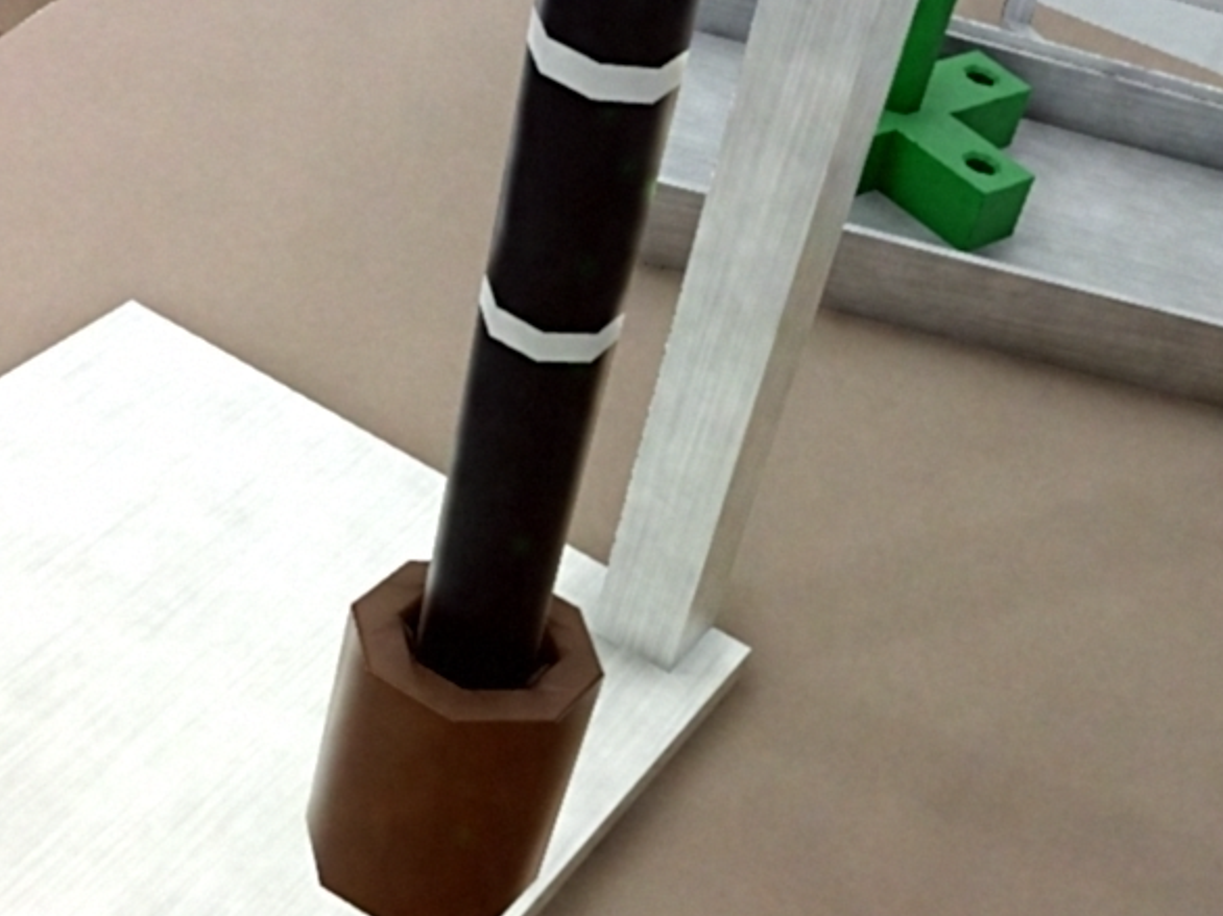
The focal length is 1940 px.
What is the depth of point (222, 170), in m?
0.51
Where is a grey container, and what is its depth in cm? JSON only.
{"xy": [1150, 251], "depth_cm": 59.9}
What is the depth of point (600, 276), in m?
0.17
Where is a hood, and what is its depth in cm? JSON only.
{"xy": [439, 791], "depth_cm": 20.3}
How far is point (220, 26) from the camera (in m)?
0.56
